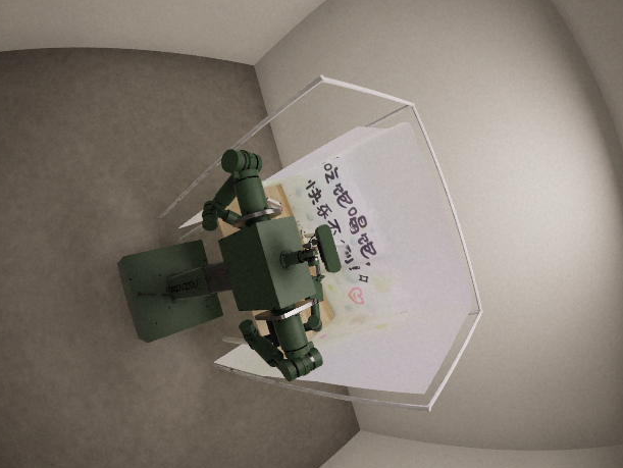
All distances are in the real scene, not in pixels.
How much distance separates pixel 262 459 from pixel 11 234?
262.2cm

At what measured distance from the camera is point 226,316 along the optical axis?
91.91 inches

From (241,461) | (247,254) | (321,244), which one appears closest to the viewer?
(321,244)

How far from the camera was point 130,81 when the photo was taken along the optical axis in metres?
2.103

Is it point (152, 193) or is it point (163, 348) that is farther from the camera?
point (152, 193)

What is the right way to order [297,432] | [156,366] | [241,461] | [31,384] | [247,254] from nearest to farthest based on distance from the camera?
1. [247,254]
2. [31,384]
3. [156,366]
4. [241,461]
5. [297,432]

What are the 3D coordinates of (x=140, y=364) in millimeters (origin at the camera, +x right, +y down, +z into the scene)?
(-1184, 900, 1767)

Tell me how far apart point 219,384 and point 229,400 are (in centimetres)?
16.2

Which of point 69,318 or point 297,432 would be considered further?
point 297,432

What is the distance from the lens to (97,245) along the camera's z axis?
175.5 centimetres

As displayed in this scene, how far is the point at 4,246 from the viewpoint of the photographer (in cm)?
127.1

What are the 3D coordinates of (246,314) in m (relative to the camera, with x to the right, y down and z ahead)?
(-0.543, 0.669, 2.460)

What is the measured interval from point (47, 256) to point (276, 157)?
2.310m

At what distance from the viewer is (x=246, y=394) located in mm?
2260

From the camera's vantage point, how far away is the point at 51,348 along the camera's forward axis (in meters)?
1.368

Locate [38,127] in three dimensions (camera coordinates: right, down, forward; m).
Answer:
(-1.989, -0.775, 1.519)

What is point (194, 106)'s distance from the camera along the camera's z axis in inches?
99.38

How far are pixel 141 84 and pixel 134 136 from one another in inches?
21.31

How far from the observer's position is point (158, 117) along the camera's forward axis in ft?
7.404

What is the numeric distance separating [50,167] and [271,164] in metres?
2.050

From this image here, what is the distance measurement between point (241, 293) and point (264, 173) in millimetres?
1978

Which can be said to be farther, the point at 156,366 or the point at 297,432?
the point at 297,432

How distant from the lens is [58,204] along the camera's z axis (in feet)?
5.235
